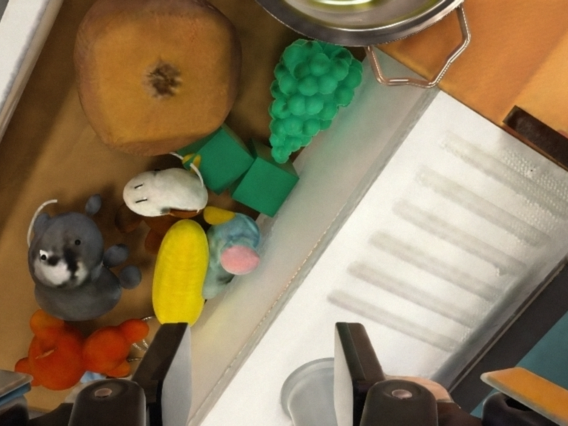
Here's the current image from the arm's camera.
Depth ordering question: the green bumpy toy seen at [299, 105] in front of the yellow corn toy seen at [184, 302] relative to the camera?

yes

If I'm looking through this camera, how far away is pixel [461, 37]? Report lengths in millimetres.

Somewhere near 239 millimetres.

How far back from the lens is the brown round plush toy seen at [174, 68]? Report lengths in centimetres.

It's about 26.0 centimetres away.

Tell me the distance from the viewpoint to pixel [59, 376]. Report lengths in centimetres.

34.8 centimetres from the camera.

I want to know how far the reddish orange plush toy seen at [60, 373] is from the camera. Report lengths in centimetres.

Estimated at 34.7 centimetres.

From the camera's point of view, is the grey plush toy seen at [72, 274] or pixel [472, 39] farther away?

The grey plush toy seen at [72, 274].

